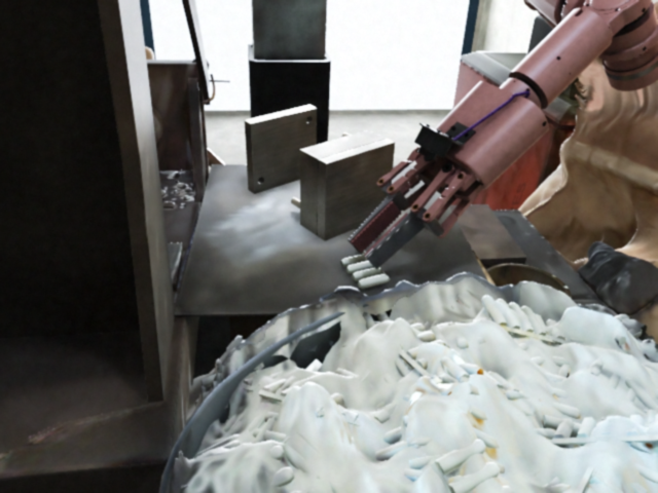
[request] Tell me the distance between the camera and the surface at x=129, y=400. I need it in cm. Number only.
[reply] 42.0
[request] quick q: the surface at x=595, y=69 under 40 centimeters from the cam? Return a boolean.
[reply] false
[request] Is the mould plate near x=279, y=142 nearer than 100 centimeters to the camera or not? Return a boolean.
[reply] true
